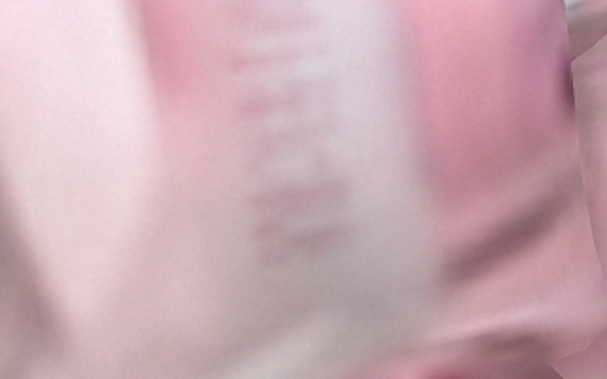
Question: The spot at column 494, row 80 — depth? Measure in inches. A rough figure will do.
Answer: 4

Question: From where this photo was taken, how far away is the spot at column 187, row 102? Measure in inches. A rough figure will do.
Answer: 3

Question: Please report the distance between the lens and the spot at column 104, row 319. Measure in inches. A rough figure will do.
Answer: 4

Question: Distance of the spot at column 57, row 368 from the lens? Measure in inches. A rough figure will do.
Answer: 4

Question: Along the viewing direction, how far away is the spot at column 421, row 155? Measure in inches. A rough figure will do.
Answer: 4

